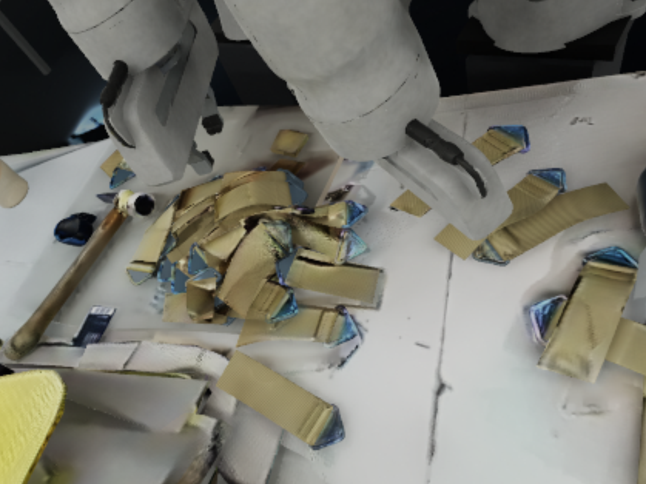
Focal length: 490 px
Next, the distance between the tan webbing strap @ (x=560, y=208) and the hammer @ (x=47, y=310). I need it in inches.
23.5 in
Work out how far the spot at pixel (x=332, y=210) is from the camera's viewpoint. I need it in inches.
21.4 in
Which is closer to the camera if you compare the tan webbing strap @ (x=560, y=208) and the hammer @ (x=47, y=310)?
the tan webbing strap
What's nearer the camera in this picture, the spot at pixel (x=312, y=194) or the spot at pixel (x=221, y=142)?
the spot at pixel (x=312, y=194)
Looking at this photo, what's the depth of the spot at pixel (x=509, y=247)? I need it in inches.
19.0 in
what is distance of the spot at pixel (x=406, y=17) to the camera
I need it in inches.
12.8 in
